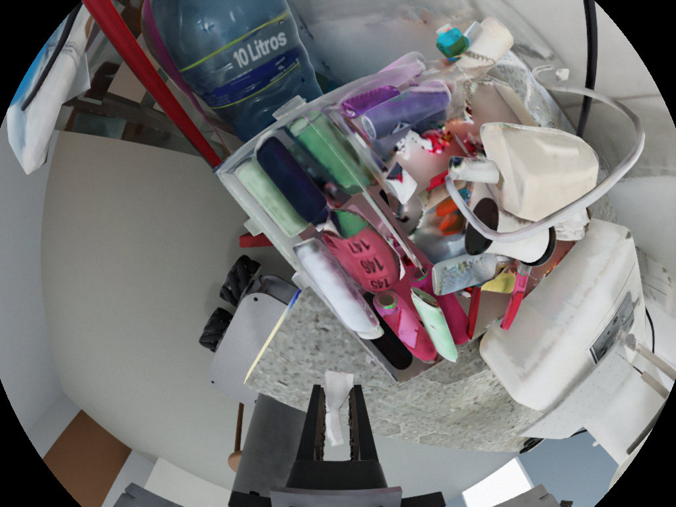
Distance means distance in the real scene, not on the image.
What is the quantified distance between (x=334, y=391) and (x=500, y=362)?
0.128 metres

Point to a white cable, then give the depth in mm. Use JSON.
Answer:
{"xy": [451, 189], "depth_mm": 84}

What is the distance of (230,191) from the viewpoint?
0.109m

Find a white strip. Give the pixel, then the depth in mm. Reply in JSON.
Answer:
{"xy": [332, 382], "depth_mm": 123}

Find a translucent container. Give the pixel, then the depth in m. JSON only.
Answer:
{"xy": [484, 263], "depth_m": 0.112}

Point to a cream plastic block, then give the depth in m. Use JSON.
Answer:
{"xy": [548, 164], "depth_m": 0.074}

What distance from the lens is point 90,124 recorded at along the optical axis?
0.580ft

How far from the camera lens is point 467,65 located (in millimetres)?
93

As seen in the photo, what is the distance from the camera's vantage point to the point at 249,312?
2.203 feet

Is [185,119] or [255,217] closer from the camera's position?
[255,217]

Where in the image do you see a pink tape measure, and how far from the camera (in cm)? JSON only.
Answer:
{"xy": [384, 272], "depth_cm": 11.1}

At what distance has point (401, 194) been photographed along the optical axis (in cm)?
10.8

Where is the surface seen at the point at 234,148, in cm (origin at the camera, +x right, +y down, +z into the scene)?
(-17.3, -17.4, 36.4)

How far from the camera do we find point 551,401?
125mm

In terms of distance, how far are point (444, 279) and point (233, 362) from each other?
0.807 meters

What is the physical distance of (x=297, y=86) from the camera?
0.899ft

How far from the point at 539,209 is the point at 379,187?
9.1 centimetres

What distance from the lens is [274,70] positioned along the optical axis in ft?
0.783

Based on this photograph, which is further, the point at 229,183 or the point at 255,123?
the point at 255,123

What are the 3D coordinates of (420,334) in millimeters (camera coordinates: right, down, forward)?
(47, 46, 131)

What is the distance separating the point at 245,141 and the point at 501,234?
14.72 inches

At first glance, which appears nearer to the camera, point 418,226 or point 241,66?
point 418,226

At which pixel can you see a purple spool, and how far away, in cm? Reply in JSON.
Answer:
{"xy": [379, 121], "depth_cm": 9.4}
